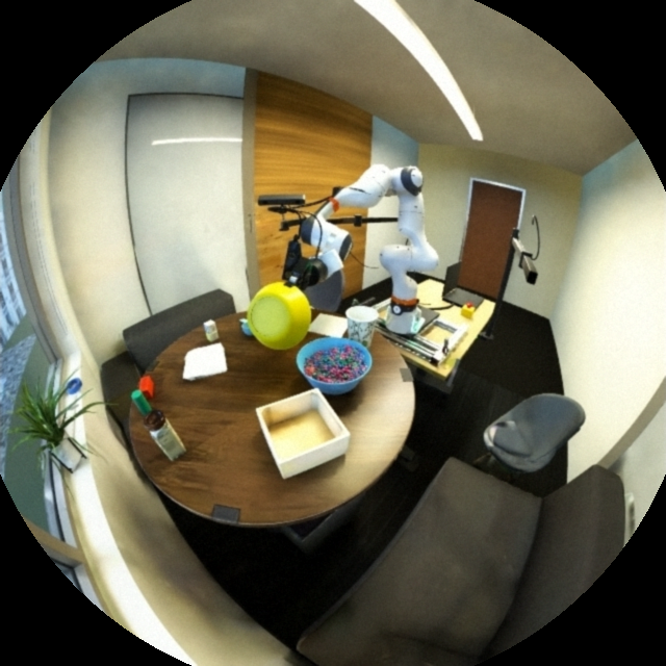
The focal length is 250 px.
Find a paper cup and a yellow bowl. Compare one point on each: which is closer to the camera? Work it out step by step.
Paper cup: at (363, 324), depth ≈ 63.6 cm
Yellow bowl: at (287, 324), depth ≈ 56.3 cm
Comparison: 56.3 < 63.6
Closer to the camera: yellow bowl
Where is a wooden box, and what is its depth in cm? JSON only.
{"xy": [315, 425], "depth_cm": 48.3}
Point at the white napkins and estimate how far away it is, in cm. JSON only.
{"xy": [195, 360], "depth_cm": 63.0}
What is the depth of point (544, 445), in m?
0.84
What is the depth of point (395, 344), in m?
1.12
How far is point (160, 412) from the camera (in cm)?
35.9
